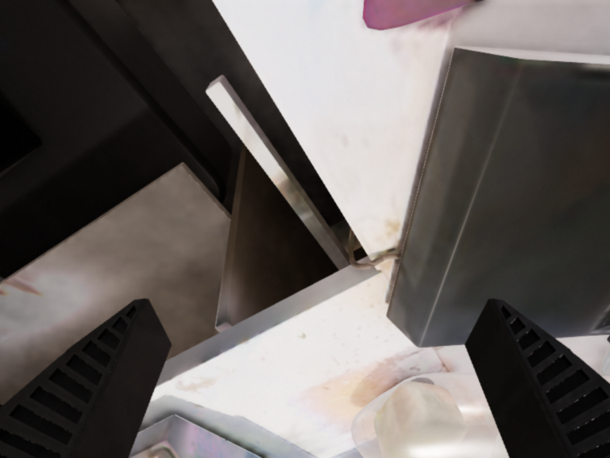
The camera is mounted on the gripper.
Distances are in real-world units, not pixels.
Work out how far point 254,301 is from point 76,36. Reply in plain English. I'd say 51.8 cm.
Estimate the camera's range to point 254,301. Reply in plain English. Roughly 48.6 cm from the viewpoint.
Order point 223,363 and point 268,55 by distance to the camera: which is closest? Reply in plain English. Point 268,55 is nearer.
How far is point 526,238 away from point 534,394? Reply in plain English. roughly 21.0 cm
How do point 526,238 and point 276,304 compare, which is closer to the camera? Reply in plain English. The nearer one is point 526,238.
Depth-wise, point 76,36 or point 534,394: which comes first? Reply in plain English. Pretty sure it's point 534,394.
